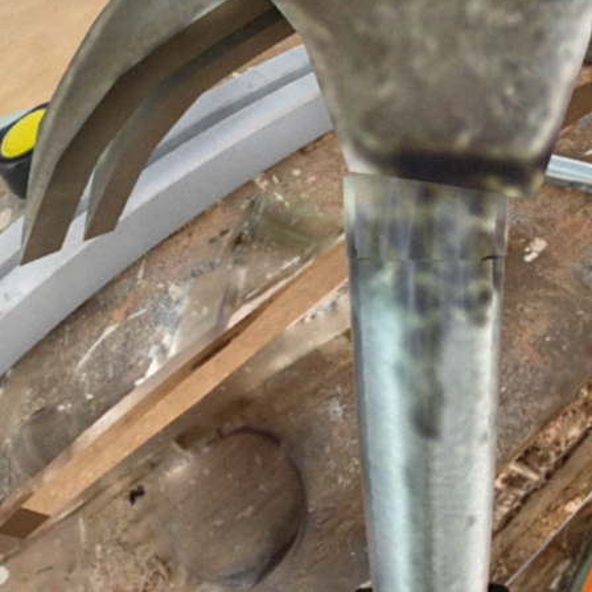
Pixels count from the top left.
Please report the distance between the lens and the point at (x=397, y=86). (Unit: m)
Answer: around 0.053 m
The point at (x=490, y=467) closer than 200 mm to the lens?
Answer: yes
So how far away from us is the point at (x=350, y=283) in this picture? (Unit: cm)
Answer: around 6.7 cm
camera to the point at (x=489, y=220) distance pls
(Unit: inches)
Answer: around 2.3 in
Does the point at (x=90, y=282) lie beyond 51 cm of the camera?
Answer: no
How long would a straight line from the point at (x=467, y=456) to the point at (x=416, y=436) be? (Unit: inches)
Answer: around 0.3 in
